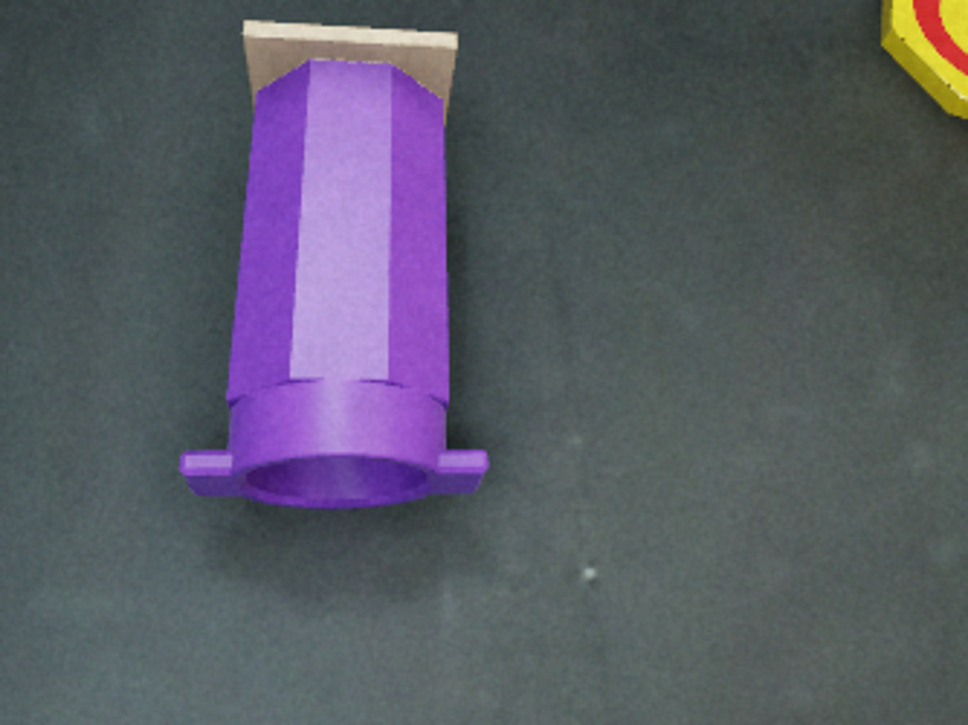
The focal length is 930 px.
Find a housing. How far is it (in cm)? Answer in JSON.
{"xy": [343, 421], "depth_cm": 12.4}
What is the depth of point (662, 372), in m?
0.17
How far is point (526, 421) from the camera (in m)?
0.16
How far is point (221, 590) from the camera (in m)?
0.14
